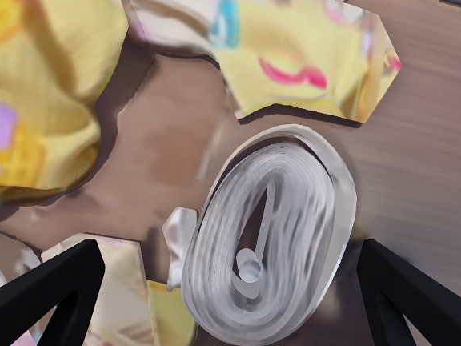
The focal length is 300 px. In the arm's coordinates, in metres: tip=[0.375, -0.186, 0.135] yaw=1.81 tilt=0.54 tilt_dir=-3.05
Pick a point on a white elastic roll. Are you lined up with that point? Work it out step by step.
White elastic roll: pixel (254, 311)
Going straight down, the gripper lands at: (227, 229)
Offset right in the picture ≈ 0.012 m
Offset up in the picture ≈ -0.039 m
Picture right, in the arm's axes = (cos(yaw), sin(yaw)) = (cos(1.81), sin(1.81)) = (-0.237, 0.972)
Picture up, in the arm's axes = (-sin(yaw), cos(yaw)) = (-0.972, -0.237)
Move = offset right * picture right + offset up * picture up = 0.012 * (-0.237, 0.972) + (-0.039) * (-0.972, -0.237) = (0.035, 0.021) m
Goal = tip + move = (0.375, -0.186) + (0.035, 0.021) = (0.410, -0.165) m
Distance to move = sqrt(0.035^2 + 0.021^2) = 0.041 m
Lined up (within 0.02 m)? 0.041 >= 0.02, so no
